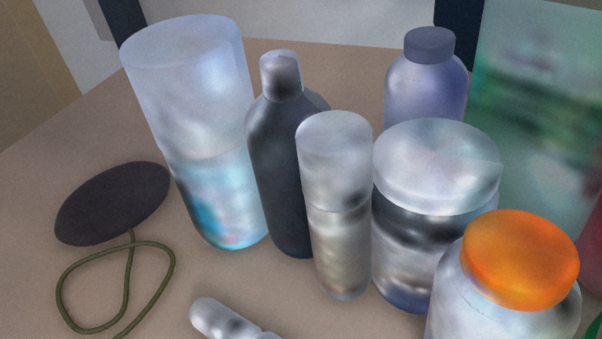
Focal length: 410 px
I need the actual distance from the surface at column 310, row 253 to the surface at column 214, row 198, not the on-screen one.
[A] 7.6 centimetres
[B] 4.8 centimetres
A
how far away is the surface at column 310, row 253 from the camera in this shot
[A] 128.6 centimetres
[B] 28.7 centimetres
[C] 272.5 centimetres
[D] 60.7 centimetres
B
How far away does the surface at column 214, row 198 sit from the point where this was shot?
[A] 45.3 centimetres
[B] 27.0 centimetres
B
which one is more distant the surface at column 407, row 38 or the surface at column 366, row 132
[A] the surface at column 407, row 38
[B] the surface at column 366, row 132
A
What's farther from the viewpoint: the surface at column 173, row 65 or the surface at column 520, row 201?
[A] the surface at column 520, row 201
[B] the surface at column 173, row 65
A
